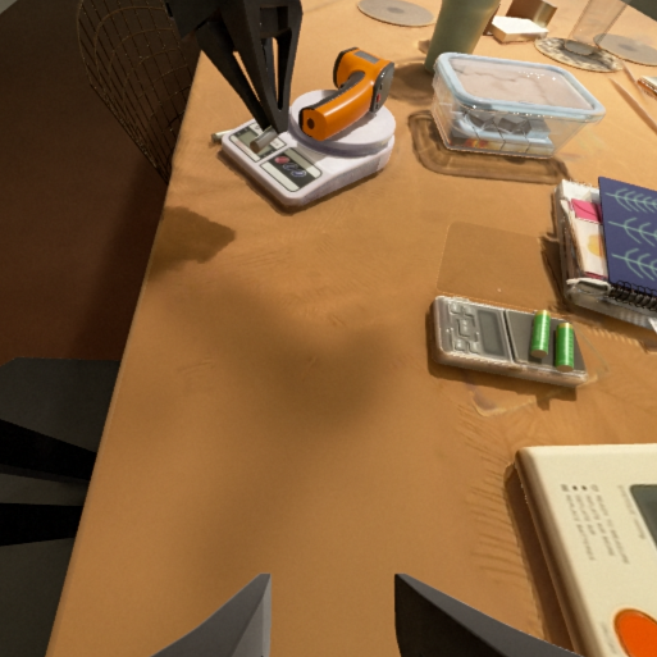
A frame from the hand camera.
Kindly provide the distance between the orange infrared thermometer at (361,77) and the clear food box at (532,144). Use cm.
24.7 cm.

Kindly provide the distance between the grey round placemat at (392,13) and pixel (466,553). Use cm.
100.1 cm.

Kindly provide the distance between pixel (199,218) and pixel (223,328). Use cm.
13.6 cm.

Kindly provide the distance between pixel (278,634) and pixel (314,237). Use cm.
30.4 cm.

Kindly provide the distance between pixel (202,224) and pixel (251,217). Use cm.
5.0 cm.

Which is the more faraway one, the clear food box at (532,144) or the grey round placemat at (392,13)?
The grey round placemat.

